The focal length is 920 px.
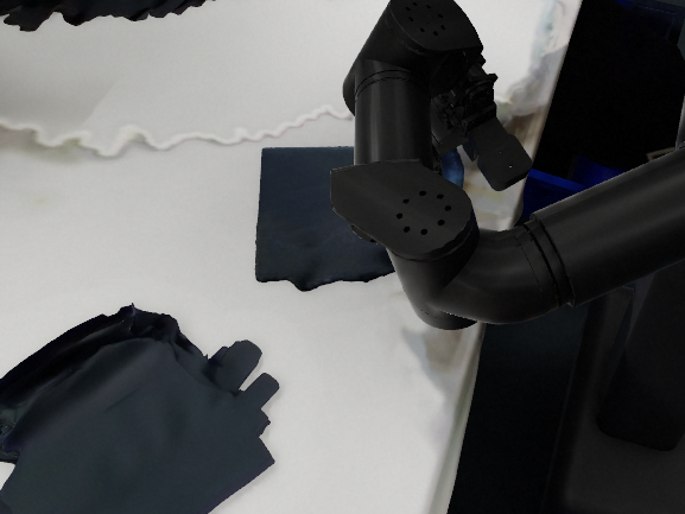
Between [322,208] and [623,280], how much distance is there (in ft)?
1.965

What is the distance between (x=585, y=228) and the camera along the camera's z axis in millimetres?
715

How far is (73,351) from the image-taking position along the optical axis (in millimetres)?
1131

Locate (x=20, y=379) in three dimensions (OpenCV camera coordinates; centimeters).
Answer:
(-38.3, 14.6, 111.2)

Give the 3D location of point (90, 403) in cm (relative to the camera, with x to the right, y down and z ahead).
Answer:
(-29.3, 17.0, 108.7)

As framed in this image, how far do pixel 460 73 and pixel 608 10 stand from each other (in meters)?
1.426

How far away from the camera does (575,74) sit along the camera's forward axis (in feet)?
6.744

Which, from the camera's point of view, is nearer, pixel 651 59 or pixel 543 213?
pixel 543 213

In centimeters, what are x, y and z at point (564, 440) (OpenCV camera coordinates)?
(37.9, 31.4, 157.1)

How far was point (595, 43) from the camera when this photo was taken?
2.112 meters

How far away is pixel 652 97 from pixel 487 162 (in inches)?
46.51

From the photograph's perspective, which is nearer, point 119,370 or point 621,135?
point 119,370

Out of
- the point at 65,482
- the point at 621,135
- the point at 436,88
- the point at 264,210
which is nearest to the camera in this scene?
the point at 436,88

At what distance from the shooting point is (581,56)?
208.4 cm

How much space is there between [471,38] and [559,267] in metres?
0.295

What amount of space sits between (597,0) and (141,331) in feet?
5.133

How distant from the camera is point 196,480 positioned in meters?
1.046

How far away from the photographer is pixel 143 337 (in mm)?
1124

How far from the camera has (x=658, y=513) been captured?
1471mm

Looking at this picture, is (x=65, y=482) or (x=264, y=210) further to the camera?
(x=264, y=210)

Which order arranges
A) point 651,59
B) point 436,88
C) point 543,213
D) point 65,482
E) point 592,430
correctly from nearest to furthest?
1. point 543,213
2. point 436,88
3. point 65,482
4. point 592,430
5. point 651,59

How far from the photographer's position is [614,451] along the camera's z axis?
1.532 metres

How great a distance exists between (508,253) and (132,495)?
55.2 cm
